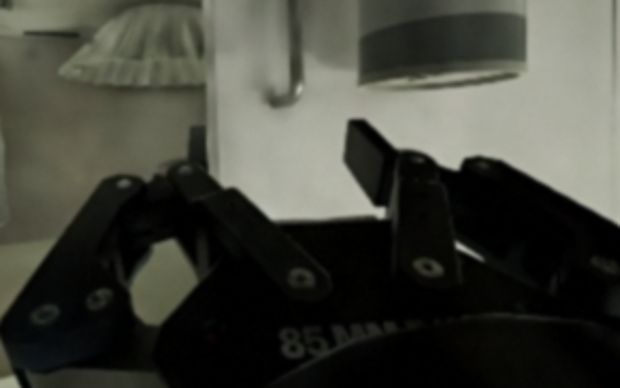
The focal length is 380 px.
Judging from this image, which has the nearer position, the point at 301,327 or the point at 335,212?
the point at 301,327

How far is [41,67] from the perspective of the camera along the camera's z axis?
1.281 feet

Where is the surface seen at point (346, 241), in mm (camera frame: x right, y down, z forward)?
(7, 11, 98)

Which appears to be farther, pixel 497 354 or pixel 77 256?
pixel 77 256

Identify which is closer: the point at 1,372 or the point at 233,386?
the point at 233,386

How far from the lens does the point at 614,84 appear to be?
0.421 m

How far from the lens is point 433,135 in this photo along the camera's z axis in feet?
0.996

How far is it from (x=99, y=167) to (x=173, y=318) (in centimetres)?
45.6

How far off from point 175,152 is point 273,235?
458 millimetres

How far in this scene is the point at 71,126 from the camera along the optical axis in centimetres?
42.0

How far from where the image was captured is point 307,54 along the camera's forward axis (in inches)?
9.32

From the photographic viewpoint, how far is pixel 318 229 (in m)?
0.101

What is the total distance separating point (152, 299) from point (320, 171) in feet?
0.549

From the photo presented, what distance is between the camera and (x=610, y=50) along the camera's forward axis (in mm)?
411

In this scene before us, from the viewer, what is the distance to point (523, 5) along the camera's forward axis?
0.183m

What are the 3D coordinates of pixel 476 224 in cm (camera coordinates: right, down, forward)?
(5.0, 0.8, 13.9)

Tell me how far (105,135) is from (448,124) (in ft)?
1.291
